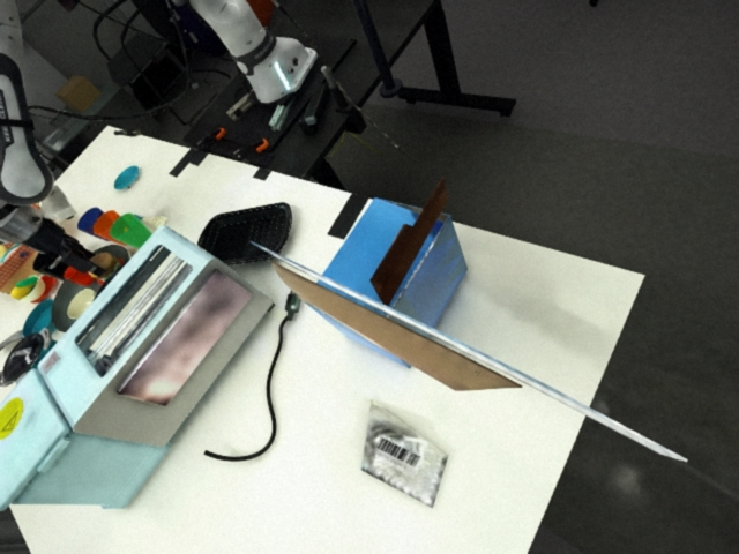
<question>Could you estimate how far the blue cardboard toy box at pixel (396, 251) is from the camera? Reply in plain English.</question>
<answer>The estimated depth of the blue cardboard toy box at pixel (396, 251) from the camera is 18.9 inches.</answer>
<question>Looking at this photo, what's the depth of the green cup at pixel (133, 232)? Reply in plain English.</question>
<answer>From the viewpoint of this photo, the green cup at pixel (133, 232) is 39.8 inches away.</answer>
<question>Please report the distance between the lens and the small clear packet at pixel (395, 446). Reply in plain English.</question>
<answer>From the viewpoint of this photo, the small clear packet at pixel (395, 446) is 23.0 inches away.</answer>
